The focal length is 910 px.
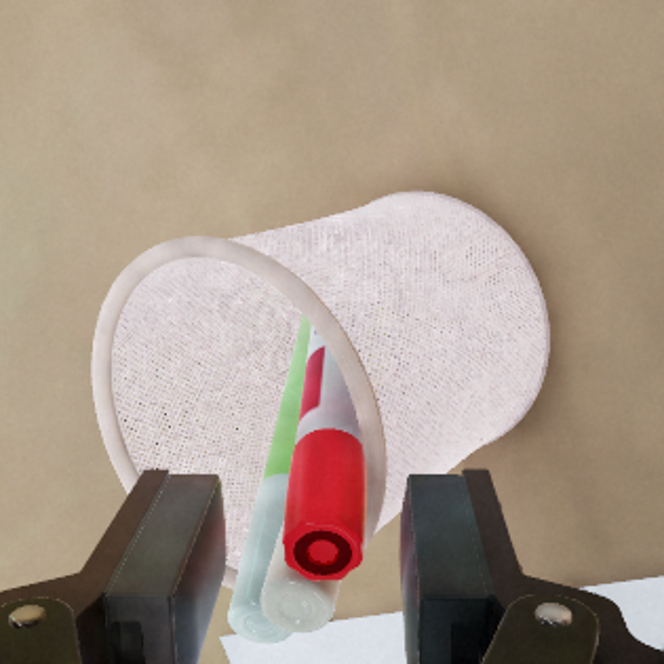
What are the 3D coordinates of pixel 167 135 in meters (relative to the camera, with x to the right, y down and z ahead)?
(-0.059, -0.071, 0.331)

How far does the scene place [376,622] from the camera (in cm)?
32.9

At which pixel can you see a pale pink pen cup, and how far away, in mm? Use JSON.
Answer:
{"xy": [481, 380], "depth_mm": 231}

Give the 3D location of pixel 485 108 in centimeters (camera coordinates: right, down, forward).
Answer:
(4.3, -6.3, 25.7)

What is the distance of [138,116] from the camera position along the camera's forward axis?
33.7cm

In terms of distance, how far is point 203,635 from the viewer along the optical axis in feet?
0.467

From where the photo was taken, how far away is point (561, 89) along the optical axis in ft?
0.797

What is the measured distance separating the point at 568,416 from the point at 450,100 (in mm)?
98

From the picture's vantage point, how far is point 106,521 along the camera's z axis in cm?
41.5

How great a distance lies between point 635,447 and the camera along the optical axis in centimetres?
25.6

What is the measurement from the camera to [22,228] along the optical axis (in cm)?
39.4

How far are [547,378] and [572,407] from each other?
11mm

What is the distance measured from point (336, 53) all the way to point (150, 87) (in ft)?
0.270

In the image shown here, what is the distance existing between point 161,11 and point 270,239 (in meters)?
0.144

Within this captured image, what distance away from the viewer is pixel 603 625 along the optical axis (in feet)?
0.389
